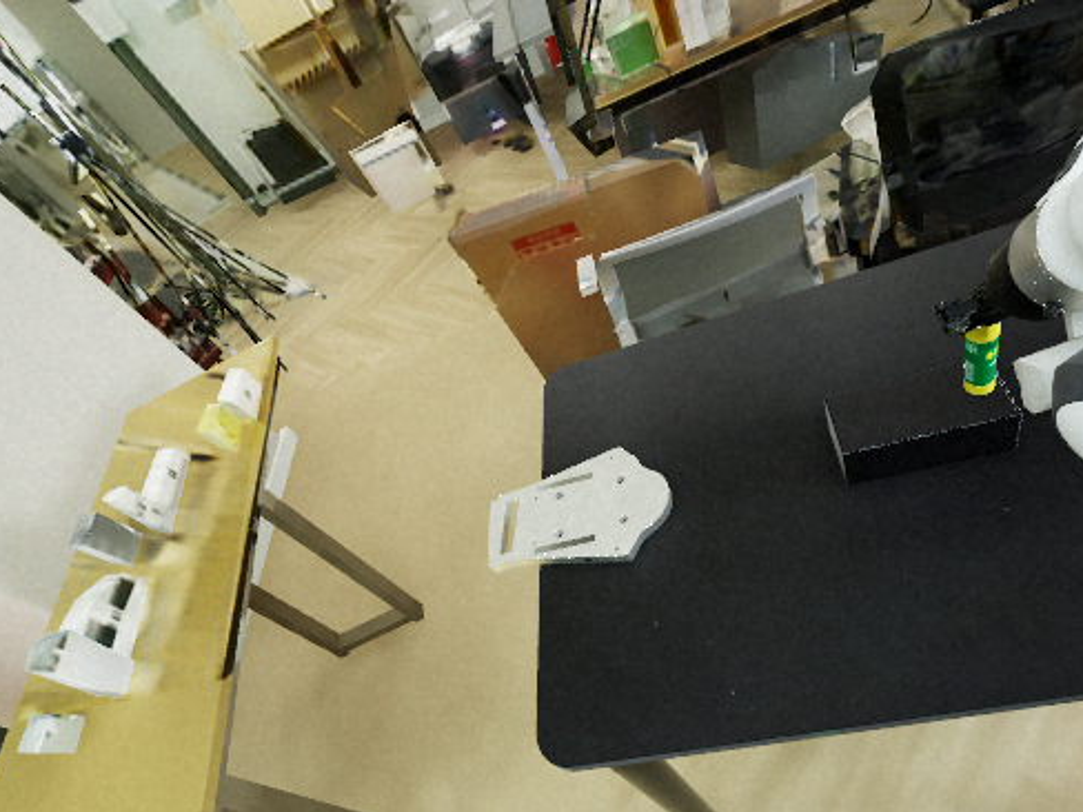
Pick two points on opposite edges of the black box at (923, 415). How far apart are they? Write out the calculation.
True span ~ 12.3 cm
Edge pixels: (914, 372), (934, 467)
Apparent span = sqrt((934 - 914)**2 + (467 - 372)**2) = 97 px
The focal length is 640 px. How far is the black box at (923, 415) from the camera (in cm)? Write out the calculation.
Depth = focal length * true span / apparent span = 640 * 12.3 / 97 = 81.2 cm
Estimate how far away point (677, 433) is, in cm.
100.6
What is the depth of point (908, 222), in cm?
136.7
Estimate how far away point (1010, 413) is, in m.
0.742
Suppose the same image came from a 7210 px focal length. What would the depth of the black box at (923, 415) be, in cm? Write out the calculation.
Depth = focal length * true span / apparent span = 7210 * 12.3 / 97 = 914.3 cm
